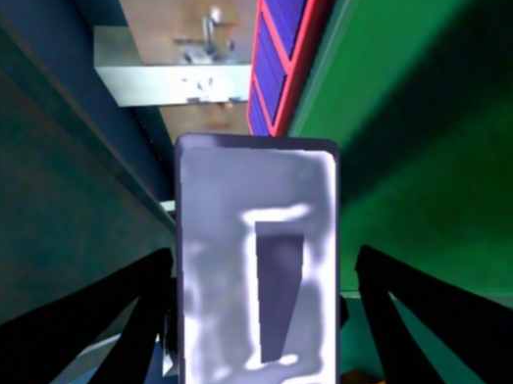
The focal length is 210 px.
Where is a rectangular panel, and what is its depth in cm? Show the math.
Position in the image: (249, 241)
Edge pixels: (176, 287), (340, 287)
Size in pixels = 340 - 176 = 164 px
Actual size ≈ 8.5 cm
Distance from the camera = focal length × actual size / size in pixels = 210 × 8.5 / 164 = 10.9 cm
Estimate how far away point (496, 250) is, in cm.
18.0
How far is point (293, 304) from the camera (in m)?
0.108
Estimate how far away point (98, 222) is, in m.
0.386
